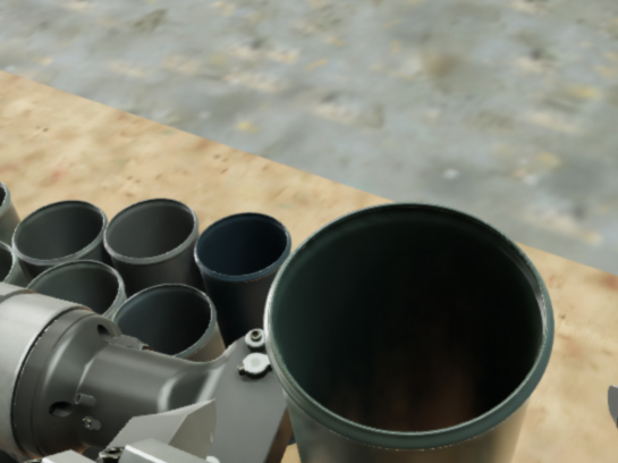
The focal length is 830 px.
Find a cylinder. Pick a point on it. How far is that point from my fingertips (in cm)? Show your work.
Where the fingertips would meet: pixel (407, 391), depth ≈ 23.3 cm
Cylinder: pixel (468, 320), depth ≈ 32.0 cm
Ahead = object depth - fingertip depth = 32.0 - 23.3 = 8.7 cm
Right of the fingertips ≈ 2.7 cm
Down from the fingertips ≈ -1.5 cm
Total distance = sqrt(ahead^2 + right^2 + down^2) = sqrt(8.7^2 + 2.7^2 + (-1.5)^2) = 9.2 cm
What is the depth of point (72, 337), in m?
0.37
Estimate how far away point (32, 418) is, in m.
0.36
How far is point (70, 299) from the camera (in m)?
0.77
